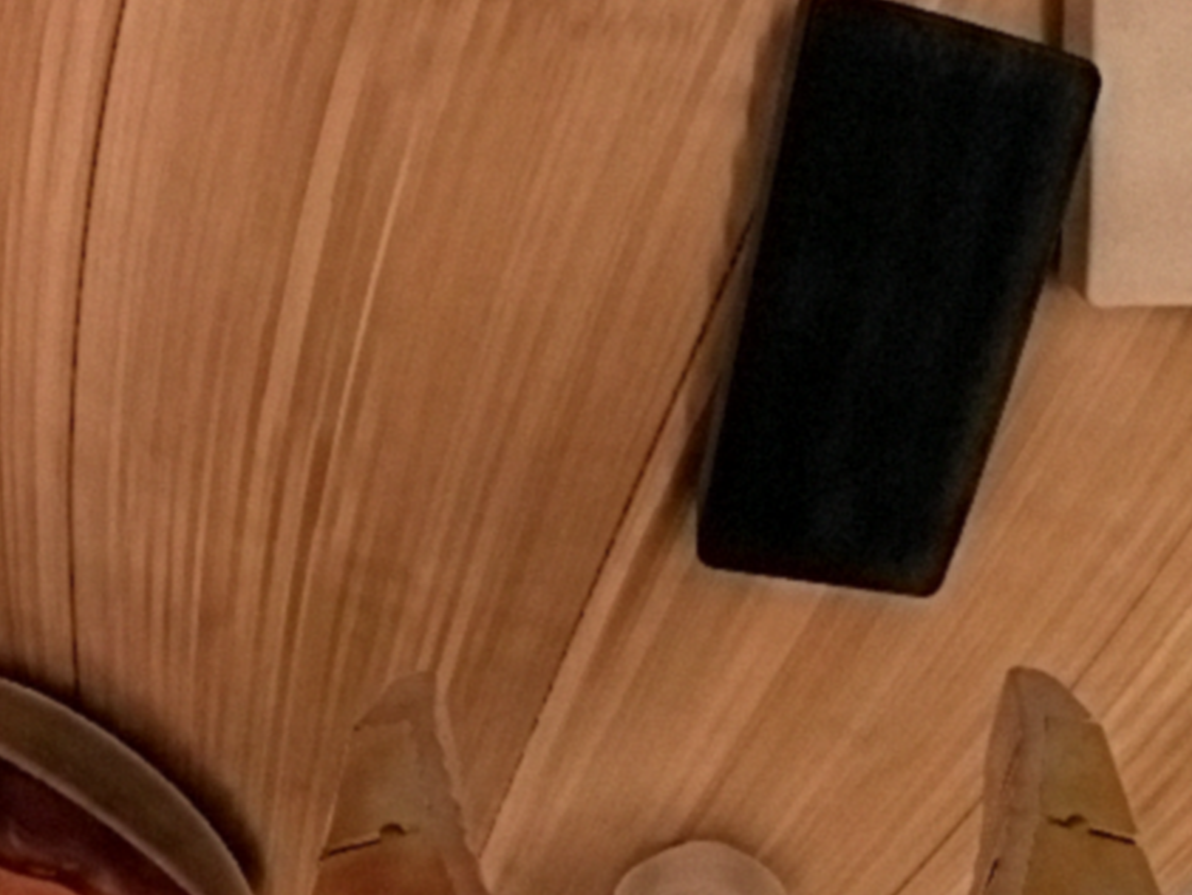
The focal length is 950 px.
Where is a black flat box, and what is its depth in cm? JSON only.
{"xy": [873, 409], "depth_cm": 19.9}
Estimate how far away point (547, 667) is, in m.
0.271
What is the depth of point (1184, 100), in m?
0.169
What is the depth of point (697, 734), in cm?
28.5
